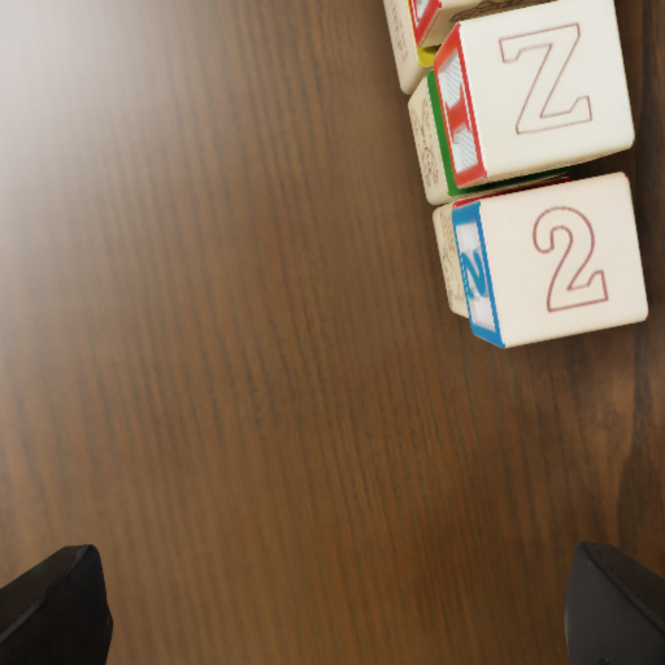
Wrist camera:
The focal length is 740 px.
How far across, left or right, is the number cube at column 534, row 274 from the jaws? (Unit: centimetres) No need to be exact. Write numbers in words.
right: four centimetres
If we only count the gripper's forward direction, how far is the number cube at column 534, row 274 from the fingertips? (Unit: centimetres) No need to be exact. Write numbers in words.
six centimetres
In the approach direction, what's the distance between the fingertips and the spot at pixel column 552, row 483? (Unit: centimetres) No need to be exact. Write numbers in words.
ten centimetres
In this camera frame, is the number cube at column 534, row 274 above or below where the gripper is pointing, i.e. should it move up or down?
up
